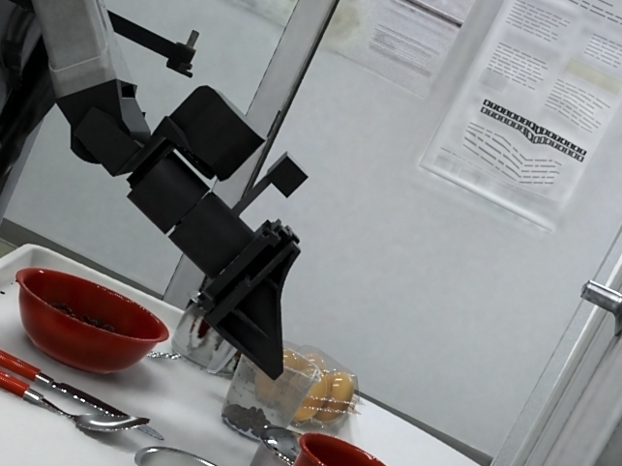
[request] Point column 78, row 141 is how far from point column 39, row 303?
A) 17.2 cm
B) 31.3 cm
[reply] A)
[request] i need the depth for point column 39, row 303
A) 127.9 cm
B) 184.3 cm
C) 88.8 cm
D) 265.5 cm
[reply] C)
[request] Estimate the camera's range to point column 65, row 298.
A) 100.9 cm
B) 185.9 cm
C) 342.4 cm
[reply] A)
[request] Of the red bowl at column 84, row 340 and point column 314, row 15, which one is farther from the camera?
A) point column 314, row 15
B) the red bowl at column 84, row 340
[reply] A)
